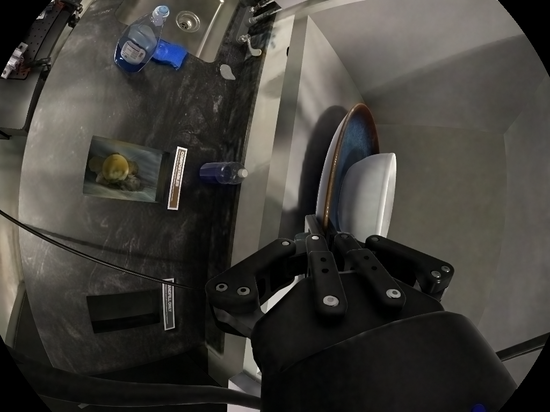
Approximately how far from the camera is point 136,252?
1.559 feet

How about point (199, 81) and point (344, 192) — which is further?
point (199, 81)

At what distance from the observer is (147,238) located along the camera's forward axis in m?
0.502

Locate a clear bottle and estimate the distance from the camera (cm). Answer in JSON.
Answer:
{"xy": [206, 175], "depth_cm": 58.5}

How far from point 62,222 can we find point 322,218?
55.5 cm

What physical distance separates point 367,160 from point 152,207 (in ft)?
1.750

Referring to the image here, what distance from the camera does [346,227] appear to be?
0.201 metres

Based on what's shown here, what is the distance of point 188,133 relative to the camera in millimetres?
562

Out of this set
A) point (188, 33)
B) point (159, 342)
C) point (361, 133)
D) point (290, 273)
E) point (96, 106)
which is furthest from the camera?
point (188, 33)

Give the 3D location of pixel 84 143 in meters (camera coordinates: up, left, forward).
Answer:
(0.147, 0.448, 0.331)

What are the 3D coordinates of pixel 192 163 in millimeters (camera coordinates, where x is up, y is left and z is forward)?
(129, 250, 592)

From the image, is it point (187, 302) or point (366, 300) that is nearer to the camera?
point (366, 300)

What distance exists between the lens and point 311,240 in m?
0.119

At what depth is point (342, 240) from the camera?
0.119m

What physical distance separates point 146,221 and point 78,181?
0.718ft

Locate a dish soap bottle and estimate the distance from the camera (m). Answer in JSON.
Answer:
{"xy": [129, 54], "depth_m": 0.308}

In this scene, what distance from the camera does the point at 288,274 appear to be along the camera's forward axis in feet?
0.387

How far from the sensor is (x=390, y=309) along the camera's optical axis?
63mm

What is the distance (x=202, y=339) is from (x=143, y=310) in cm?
25.4
